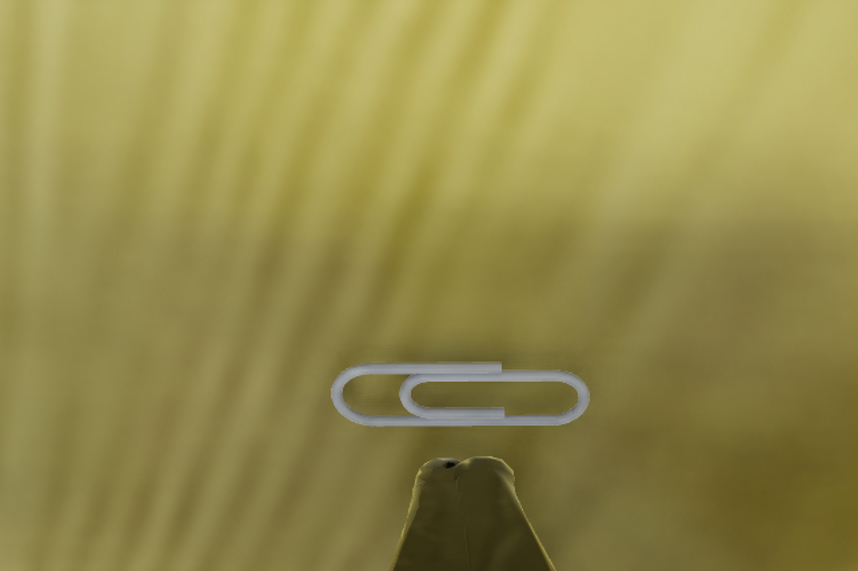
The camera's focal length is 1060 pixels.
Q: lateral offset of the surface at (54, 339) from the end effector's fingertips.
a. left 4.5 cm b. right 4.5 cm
a
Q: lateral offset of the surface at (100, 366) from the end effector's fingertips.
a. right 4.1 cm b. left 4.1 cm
b
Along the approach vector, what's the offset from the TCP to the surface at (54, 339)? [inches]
0.6 in
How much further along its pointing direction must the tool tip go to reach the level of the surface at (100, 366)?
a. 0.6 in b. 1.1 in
a
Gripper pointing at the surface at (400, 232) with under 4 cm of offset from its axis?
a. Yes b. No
a
